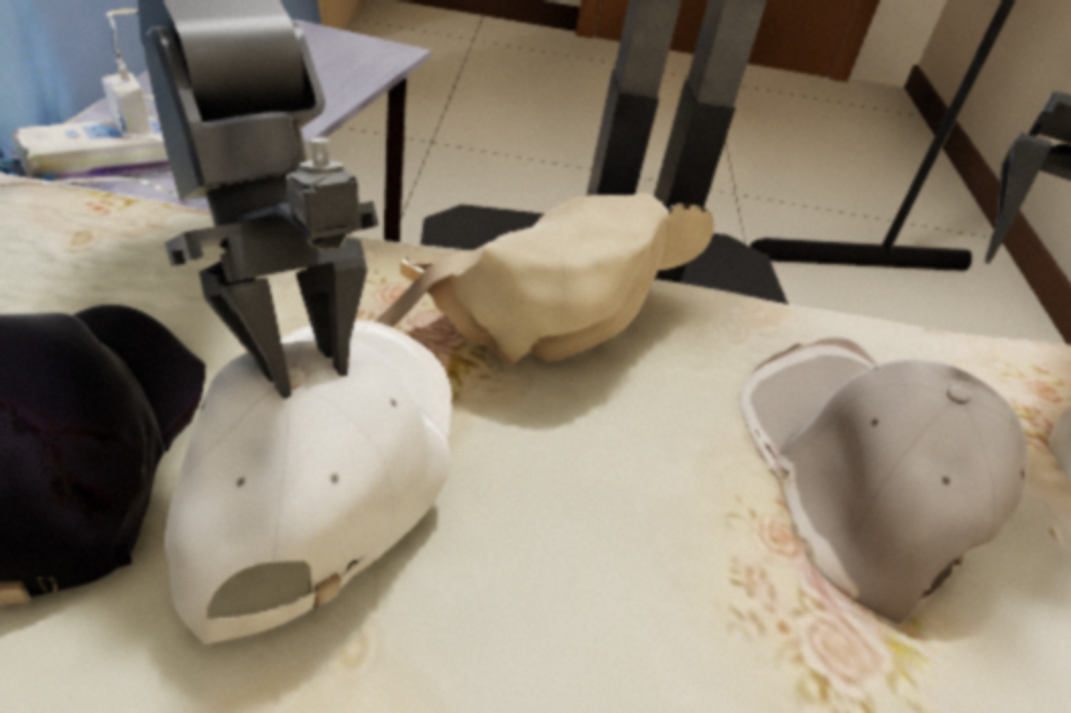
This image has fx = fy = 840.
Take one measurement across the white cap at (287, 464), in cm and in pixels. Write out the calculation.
Real size ≈ 14.4 cm
Endpoints: (213, 380), (373, 562)
Size in the image = √((373 − 213)² + (562 − 380)²) = 242 px
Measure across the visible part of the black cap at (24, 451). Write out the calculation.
Real size ≈ 17.3 cm
Endpoints: (15, 312), (35, 597)
Size in the image = √((35 − 15)² + (597 − 312)²) = 286 px
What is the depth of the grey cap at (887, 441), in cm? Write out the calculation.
Real size ≈ 16.3 cm
Endpoints: (790, 529), (965, 371)
Size in the image = √((965 − 790)² + (529 − 371)²) = 236 px
Distance = focal length × real size ÷ size in the image = 840 × 16.3 ÷ 236 = 58.0 cm
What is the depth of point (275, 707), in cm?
47.6
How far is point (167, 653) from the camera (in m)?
0.492
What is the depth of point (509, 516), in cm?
60.1
